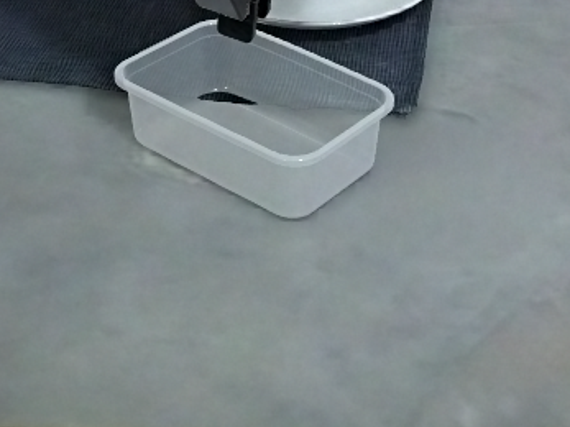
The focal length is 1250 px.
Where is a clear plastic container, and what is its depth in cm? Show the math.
Position in the image: (329, 123)
Edges: (128, 59), (371, 167)
Span in pixels = √((371 - 128)² + (167 - 59)²) = 266 px
Actual span ≈ 16.4 cm
Depth = focal length · actual span / span in pixels = 1250 · 16.4 / 266 = 77.1 cm
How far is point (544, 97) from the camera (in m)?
0.836
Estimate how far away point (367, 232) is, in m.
0.706
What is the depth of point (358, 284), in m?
0.667
